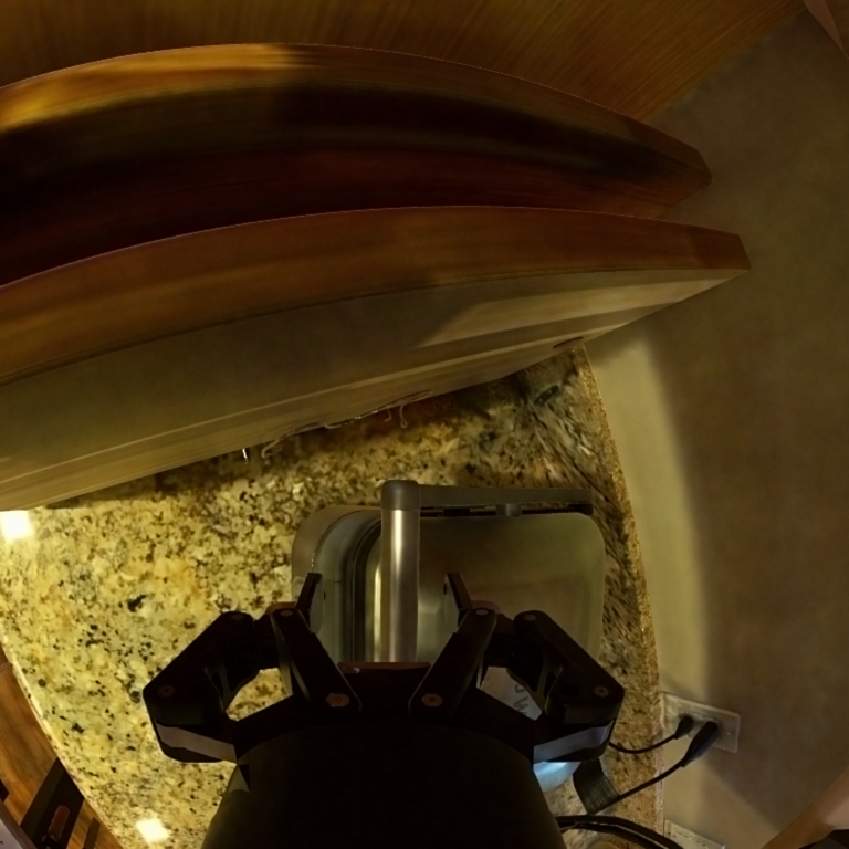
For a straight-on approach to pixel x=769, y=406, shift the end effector 30.8 centimetres right and 8.6 centimetres up.
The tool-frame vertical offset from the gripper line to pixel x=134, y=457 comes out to 5.7 centimetres up.
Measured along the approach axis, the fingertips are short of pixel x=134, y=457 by 2.6 centimetres.
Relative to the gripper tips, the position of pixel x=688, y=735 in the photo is lower.
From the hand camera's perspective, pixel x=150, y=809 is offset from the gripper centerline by 32.7 centimetres down.
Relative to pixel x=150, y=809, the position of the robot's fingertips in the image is higher.
